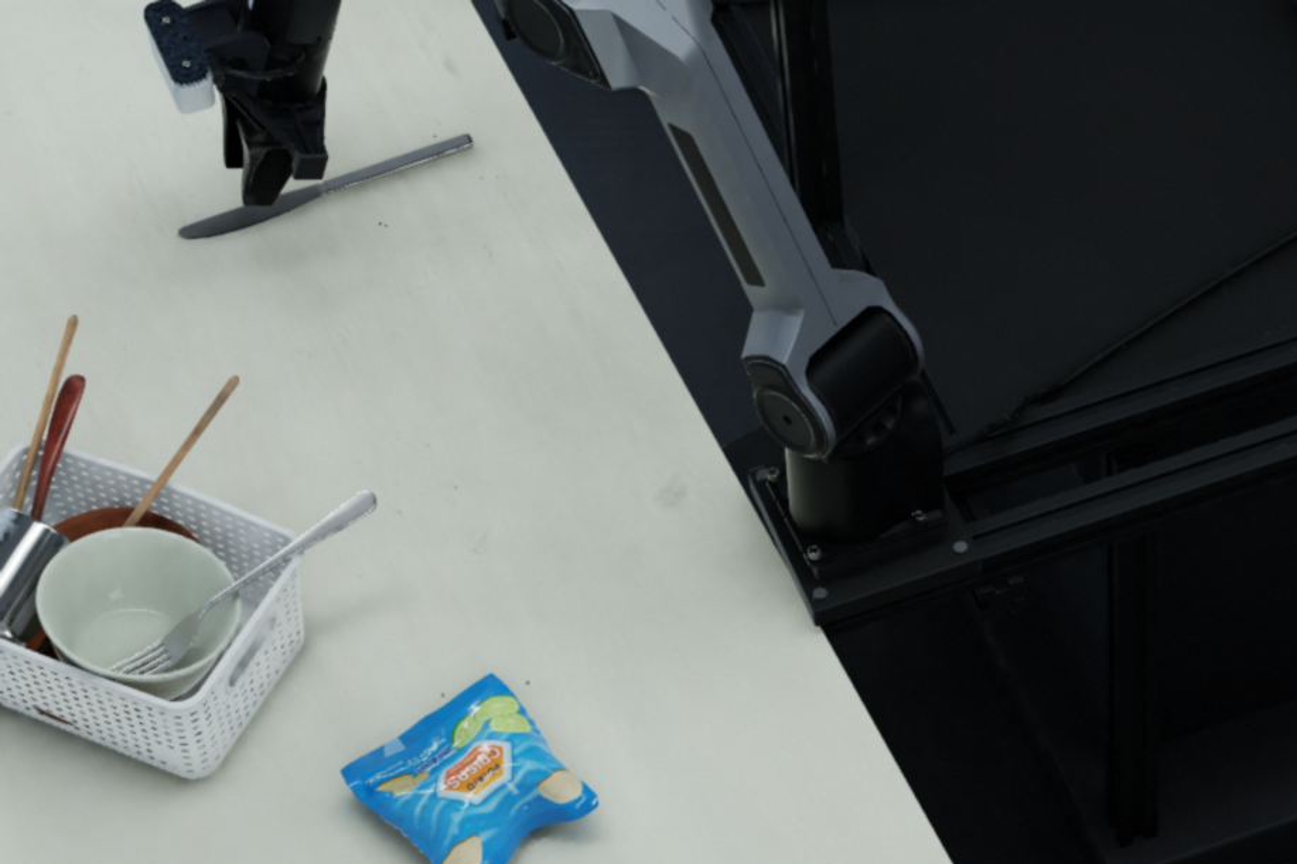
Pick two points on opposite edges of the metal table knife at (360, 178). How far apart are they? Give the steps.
Physical span ≈ 21.0 cm
Endpoints: (182, 237), (472, 141)
Span in pixels = √((472 - 182)² + (237 - 141)²) = 305 px
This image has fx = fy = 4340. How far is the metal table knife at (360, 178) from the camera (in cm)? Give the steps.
Depth = focal length · physical span / span in pixels = 4340 · 21.0 / 305 = 298.8 cm
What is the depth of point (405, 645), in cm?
273.7
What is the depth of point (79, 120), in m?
3.046
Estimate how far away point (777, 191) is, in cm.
256.0
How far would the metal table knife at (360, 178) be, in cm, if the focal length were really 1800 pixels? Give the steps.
Depth = focal length · physical span / span in pixels = 1800 · 21.0 / 305 = 123.9 cm
